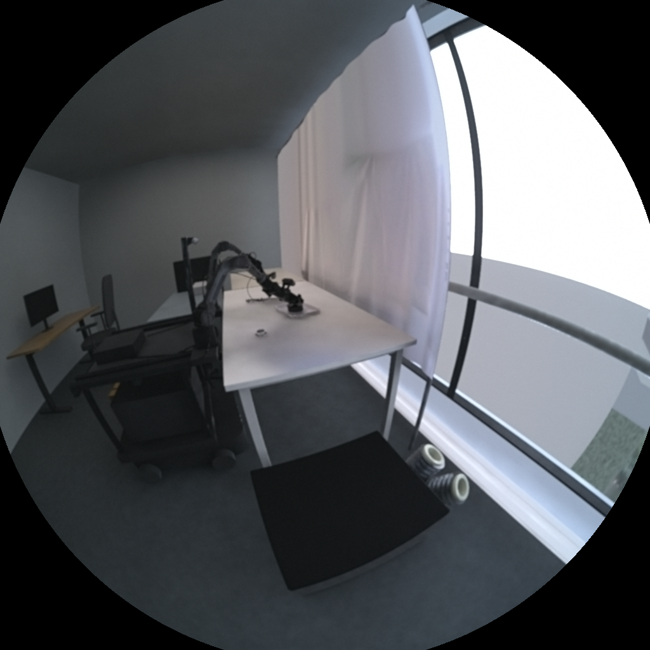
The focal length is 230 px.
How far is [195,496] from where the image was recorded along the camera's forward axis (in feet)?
2.950

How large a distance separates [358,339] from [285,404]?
994mm

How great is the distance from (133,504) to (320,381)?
67.59 inches

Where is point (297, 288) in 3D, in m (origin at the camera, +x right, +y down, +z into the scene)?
(-0.234, -0.310, 1.966)

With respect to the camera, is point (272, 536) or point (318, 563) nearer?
point (318, 563)

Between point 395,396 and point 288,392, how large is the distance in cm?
99.2

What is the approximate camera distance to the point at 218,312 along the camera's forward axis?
1.382m

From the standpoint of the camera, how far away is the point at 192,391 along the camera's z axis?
37.13 inches

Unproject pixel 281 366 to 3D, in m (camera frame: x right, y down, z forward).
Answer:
(-0.153, 0.146, 0.807)

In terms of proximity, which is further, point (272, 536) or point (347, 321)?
point (347, 321)

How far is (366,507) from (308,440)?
2.548ft

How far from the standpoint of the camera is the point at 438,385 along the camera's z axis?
1.350 m

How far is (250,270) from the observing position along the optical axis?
39.75 inches

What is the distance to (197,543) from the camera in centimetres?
64.2

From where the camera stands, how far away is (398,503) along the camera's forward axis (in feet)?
2.090

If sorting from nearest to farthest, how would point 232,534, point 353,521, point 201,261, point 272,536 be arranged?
1. point 272,536
2. point 353,521
3. point 232,534
4. point 201,261

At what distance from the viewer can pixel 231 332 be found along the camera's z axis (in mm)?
1099
